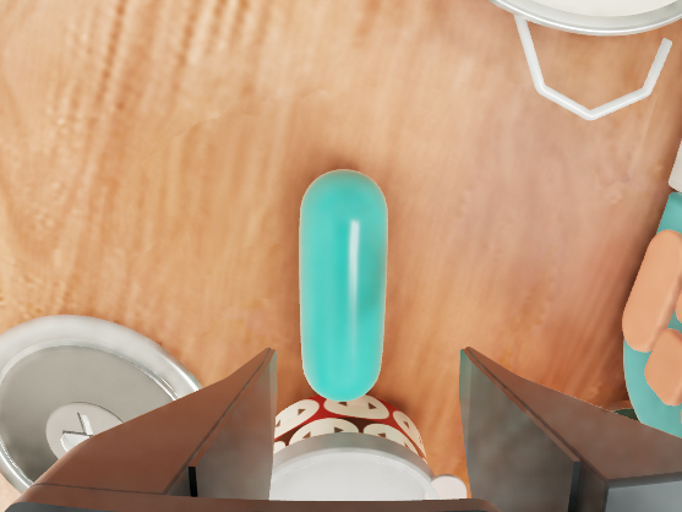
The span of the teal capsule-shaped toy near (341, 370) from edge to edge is 0.025 metres.
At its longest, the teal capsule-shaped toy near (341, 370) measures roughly 0.069 metres.
